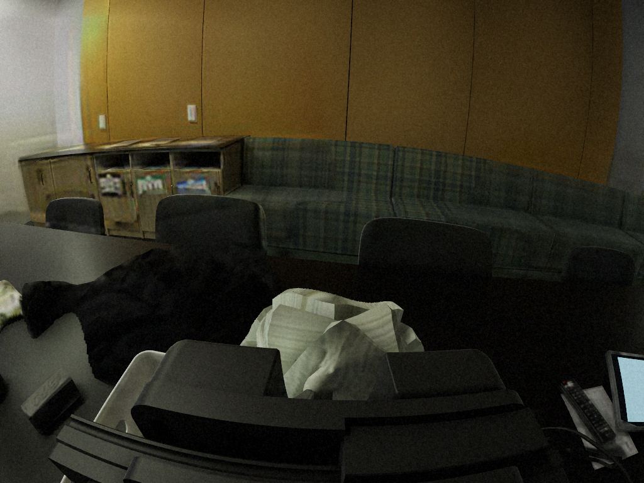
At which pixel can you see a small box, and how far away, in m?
[40,412], 0.331 m

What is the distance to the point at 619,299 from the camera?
77.4cm

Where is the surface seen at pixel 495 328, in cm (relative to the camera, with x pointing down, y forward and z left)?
(21.3, 68.3, -42.4)

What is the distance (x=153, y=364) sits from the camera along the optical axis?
0.364 m

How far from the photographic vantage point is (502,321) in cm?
70.7

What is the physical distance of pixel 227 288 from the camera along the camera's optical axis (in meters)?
0.703

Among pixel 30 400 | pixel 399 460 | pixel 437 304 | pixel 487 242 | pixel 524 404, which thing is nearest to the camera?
pixel 399 460

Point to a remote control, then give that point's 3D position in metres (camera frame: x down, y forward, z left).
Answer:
[603, 427], at (0.346, 0.354, -0.523)

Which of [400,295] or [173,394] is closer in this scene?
[173,394]

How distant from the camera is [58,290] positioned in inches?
24.56

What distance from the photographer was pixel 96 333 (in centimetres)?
54.1

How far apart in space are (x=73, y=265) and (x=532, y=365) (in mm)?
1329

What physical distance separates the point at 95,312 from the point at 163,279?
19.5cm

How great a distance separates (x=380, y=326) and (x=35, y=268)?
1.185 meters

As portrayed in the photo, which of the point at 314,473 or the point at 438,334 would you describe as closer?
the point at 314,473

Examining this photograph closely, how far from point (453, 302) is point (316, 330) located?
712mm

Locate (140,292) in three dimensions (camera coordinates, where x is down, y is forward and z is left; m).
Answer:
(0.124, 0.684, 0.440)

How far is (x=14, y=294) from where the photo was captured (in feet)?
1.926

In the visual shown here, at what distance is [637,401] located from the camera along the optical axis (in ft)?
1.159
